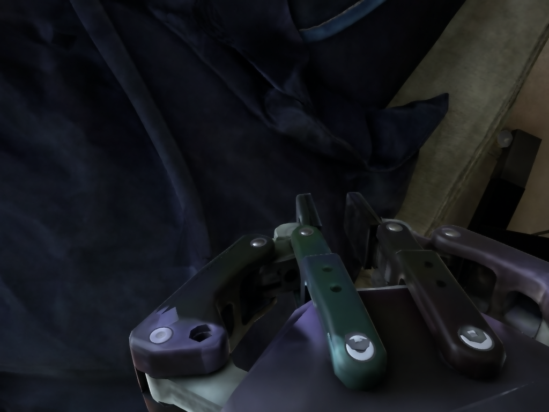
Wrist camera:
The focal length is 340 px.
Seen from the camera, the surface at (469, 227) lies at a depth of 35 inches.
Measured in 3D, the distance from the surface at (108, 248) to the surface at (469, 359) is 11 inches.
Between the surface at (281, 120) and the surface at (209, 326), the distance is 11 inches.
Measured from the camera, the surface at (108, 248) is 11 inches away.
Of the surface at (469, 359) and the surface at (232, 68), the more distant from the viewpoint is the surface at (232, 68).
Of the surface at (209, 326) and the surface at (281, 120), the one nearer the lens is the surface at (209, 326).
